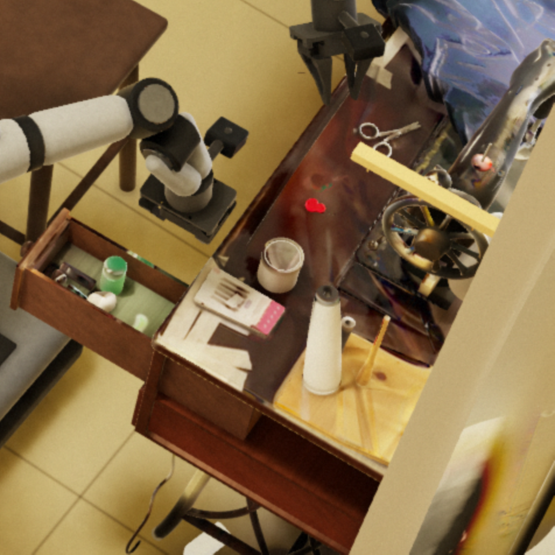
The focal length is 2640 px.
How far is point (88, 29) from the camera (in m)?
3.944
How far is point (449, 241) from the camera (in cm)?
317.1
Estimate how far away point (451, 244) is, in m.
3.177
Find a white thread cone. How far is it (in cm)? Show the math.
Pixel: (320, 336)
Opposite edges: (307, 340), (341, 340)
Span in the image = 341 - 307 = 34 px
Real span ≈ 4.1 cm
Distance from the camera = focal length * real span / span in the image = 2640 * 4.1 / 34 = 318.4 cm
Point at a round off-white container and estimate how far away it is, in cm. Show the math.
Pixel: (285, 283)
Opposite edges: (257, 273), (294, 284)
Span in the image = sqrt((294 - 257)^2 + (284 - 273)^2) = 39 px
Real span ≈ 4.8 cm
Distance from the camera = focal length * real span / span in the image = 2640 * 4.8 / 39 = 324.9 cm
